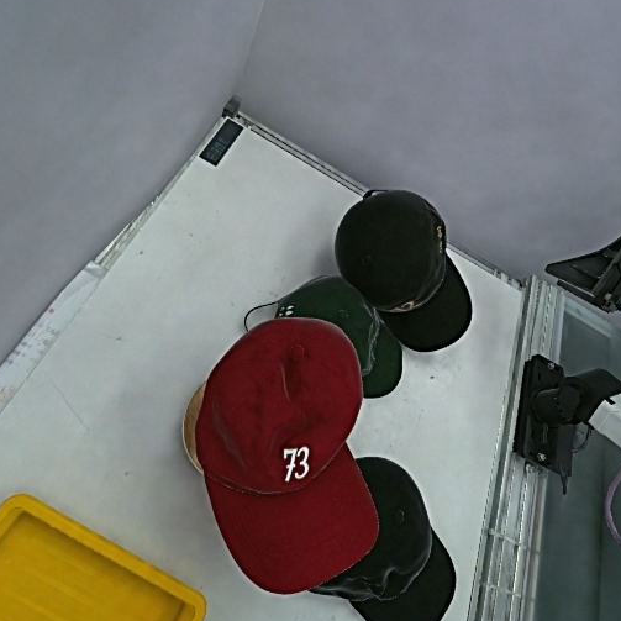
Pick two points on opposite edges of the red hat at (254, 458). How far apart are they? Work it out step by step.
True span ≈ 16.1 cm
Edges: (201, 465), (349, 448)
Apparent span = √((349 - 201)² + (465 - 448)²) = 149 px
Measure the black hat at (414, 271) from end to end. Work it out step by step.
True span ≈ 27.5 cm
Edges: (354, 204), (466, 330)
Apparent span = √((466 - 354)² + (330 - 204)²) = 169 px
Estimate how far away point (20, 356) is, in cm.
60.0
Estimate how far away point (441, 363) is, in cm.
82.9
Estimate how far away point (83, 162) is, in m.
0.45
